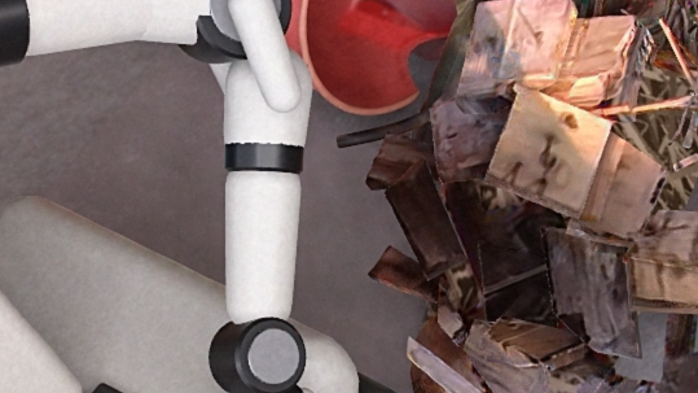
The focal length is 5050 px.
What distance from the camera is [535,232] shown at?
14.244 ft

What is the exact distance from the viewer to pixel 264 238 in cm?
408.4

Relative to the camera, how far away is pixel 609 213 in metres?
4.256

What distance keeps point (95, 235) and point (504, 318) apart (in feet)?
1.309

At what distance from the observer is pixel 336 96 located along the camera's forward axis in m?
4.623

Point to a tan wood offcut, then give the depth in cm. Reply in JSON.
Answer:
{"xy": [534, 158], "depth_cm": 424.6}

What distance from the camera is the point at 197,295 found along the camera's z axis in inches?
170.71

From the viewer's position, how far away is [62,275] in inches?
174.61

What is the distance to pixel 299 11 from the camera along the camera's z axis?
4525 millimetres

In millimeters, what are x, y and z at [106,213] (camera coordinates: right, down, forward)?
(-228, 16, 4769)

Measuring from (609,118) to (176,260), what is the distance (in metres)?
0.570

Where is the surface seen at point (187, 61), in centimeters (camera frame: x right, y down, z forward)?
(-15.5, -12.9, 485.1)

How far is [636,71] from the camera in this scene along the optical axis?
14.017 ft
